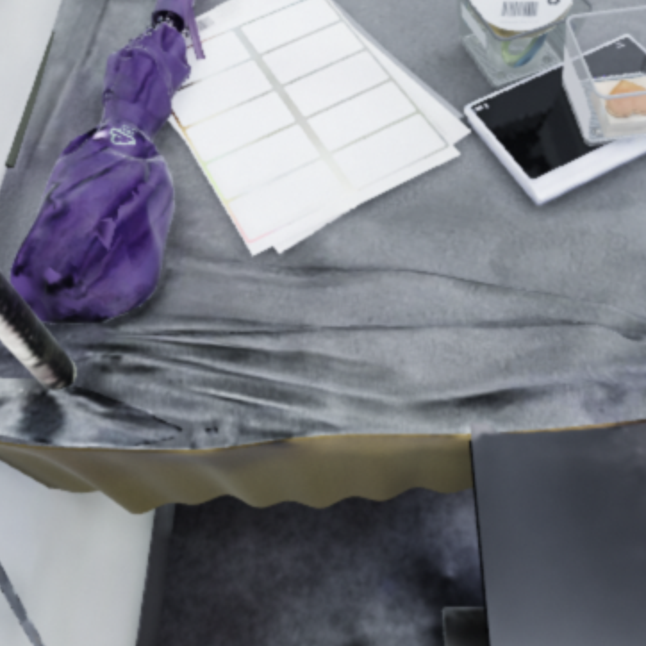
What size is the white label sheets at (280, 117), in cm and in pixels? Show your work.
True span ≈ 21.0 cm
Edge pixels: (196, 159), (383, 66)
Apparent span = √((383 − 196)² + (159 − 66)²) = 209 px
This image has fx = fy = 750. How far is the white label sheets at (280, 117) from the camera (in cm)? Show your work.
Distance = focal length × true span / apparent span = 750 × 21.0 / 209 = 75.4 cm
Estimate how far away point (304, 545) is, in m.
1.196
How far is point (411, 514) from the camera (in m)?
1.213
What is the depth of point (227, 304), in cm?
63.0
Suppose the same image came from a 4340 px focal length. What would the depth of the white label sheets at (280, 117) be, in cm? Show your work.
Distance = focal length × true span / apparent span = 4340 × 21.0 / 209 = 436.1 cm
